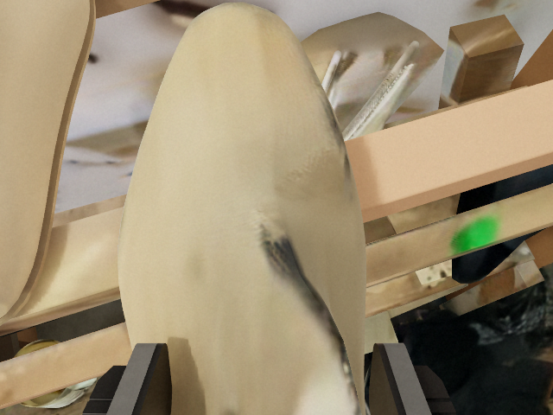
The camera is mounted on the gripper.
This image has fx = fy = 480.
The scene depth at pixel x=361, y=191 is 224 mm.
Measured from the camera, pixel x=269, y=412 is 87 mm away.
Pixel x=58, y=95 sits 229 mm from the camera.
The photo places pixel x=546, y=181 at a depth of 720 mm.
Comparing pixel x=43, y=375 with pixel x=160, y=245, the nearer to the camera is pixel x=160, y=245.
